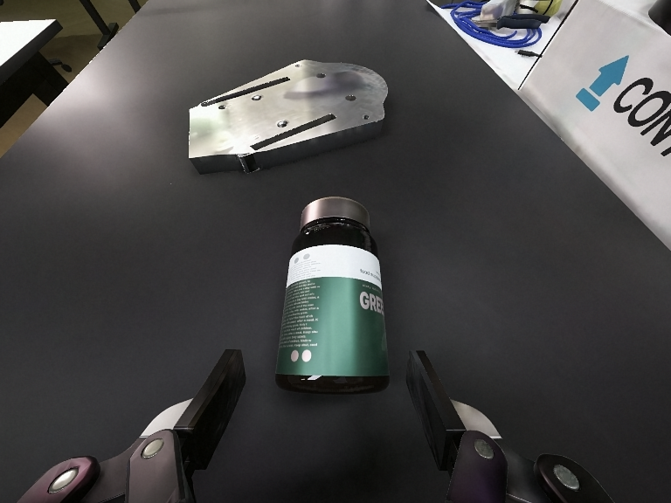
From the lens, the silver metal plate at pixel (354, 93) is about 28.5 cm away.
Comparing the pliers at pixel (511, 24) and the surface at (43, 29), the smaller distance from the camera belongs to the surface at (43, 29).
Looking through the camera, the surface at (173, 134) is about 27.9 cm away.
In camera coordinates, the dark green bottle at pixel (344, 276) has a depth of 11.7 cm.
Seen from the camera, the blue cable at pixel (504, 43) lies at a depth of 48.2 cm.
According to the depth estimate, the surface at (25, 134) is 27.7 cm from the camera.
